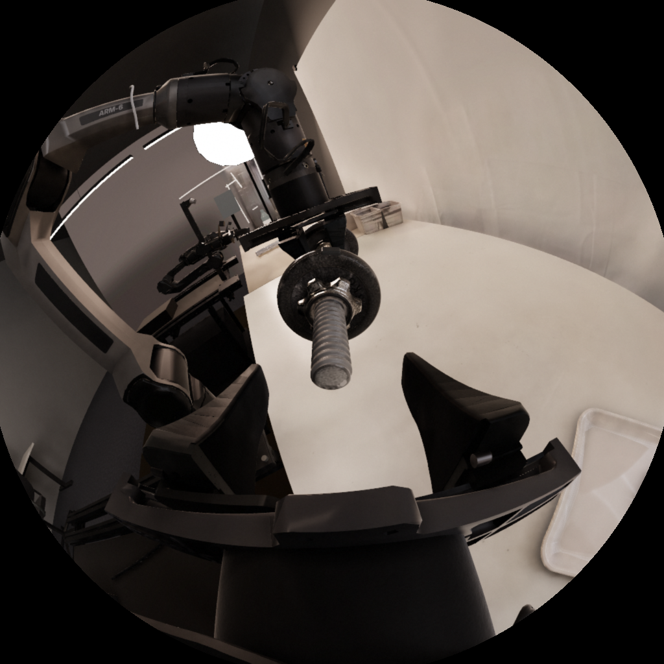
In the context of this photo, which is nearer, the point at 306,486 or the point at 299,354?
the point at 306,486

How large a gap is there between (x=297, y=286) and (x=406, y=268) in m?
0.455

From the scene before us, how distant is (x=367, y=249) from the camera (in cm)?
76.1

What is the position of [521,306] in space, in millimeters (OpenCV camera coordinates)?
(344, -47, 335)

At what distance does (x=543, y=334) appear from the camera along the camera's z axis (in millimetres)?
274

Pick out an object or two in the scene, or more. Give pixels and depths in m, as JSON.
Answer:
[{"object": "dumbbell bar", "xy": [331, 356], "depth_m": 0.131}, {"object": "silver star nut", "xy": [353, 307], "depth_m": 0.193}, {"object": "lunch box", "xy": [379, 219], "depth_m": 0.859}]

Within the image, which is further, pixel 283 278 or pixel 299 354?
pixel 299 354

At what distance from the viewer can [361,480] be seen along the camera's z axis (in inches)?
9.33

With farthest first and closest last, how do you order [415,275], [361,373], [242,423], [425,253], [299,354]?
[425,253] → [415,275] → [299,354] → [361,373] → [242,423]

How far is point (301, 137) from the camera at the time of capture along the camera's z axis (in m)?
0.178

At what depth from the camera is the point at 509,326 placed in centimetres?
31.6

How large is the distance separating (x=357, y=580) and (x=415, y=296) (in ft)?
1.619

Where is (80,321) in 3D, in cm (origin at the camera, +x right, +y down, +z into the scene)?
(-23.2, -1.0, 13.1)

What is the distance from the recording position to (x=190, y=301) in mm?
1216

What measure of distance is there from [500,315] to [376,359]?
23.6cm

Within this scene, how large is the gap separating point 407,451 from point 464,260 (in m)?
0.482

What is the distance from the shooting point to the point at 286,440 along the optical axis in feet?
1.032

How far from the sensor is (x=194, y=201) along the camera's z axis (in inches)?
39.05
